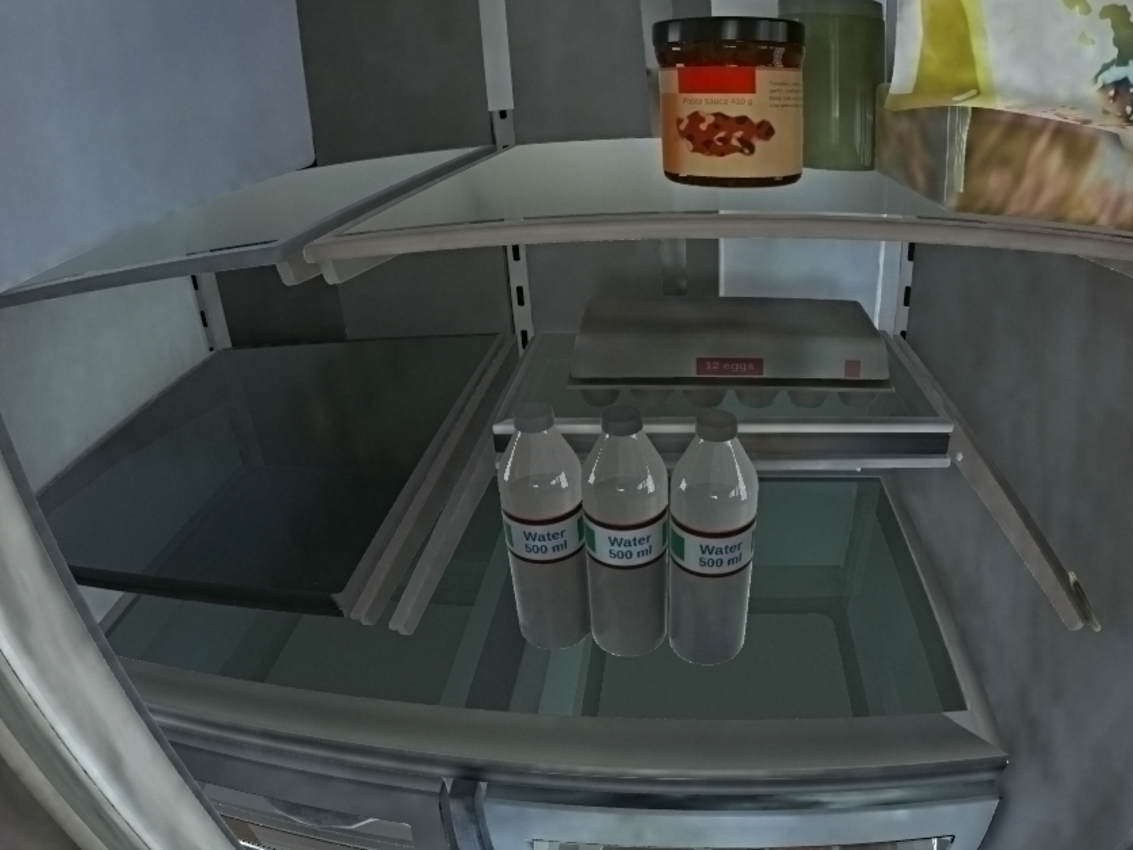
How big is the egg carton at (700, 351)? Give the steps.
Actual span ≈ 23.7 cm
Opposite edges: (573, 351), (886, 351)
Span in the image = 886 - 573 = 313 px
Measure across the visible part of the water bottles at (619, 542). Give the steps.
Actual span ≈ 6.1 cm
Opposite edges: (585, 542), (668, 542)
Span in the image = 668 - 585 = 83 px
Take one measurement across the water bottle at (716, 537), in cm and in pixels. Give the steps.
Actual span ≈ 6.1 cm
Opposite edges: (669, 535), (754, 539)
Span in the image = √((754 - 669)² + (539 - 535)²) = 85 px
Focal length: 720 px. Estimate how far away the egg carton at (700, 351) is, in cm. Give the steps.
Distance = focal length · actual span / span in the image = 720 · 23.7 / 313 = 54.5 cm
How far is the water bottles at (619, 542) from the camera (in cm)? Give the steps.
Distance = focal length · actual span / span in the image = 720 · 6.1 / 83 = 52.9 cm
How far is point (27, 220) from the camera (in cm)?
31.7
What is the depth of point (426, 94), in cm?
63.1
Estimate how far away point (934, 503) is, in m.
0.626
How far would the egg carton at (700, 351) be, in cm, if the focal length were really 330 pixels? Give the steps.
Distance = focal length · actual span / span in the image = 330 · 23.7 / 313 = 25.0 cm
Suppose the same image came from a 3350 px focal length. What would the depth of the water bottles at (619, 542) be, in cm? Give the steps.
Distance = focal length · actual span / span in the image = 3350 · 6.1 / 83 = 246.2 cm
